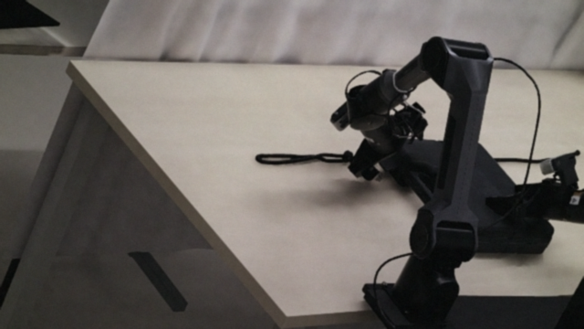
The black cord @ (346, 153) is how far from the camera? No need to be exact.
Approximately 3.9 metres.

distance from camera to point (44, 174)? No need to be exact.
Approximately 4.0 metres.

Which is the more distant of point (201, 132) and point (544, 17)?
I think point (544, 17).

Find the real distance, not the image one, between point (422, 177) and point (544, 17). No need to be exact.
Somewhere around 0.7 metres.

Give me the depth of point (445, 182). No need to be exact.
Point (445, 182) sits about 3.4 metres away.

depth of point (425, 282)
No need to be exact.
Estimated at 3.4 metres.

